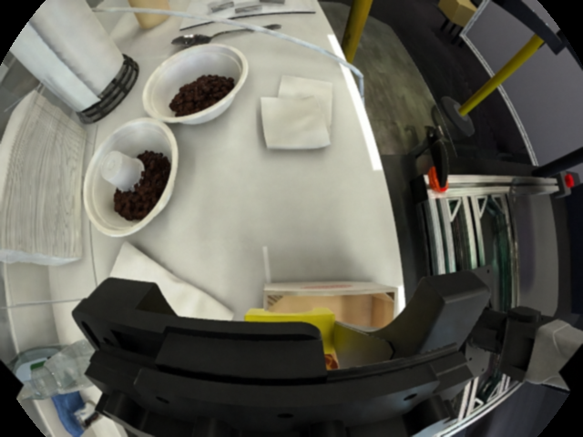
[request] Quick one: lateral offset from the jaws to the white bowl at x=190, y=62 (cm)? Positive means right.
[reply] -15.0
[request] Please estimate how far the white bowl at x=190, y=62 lies ahead of the gripper tips along its pointing axis. Use cm.
[reply] 24.1
[request] Exercise: find the lateral displacement from the fingertips to the white napkin at x=292, y=108. Use cm. Positive means right.
[reply] 0.9
[request] If the gripper moves 40 centimetres in the direction it points, is it still short of the white napkin at x=292, y=108, or not? Answer yes or no.
[reply] no
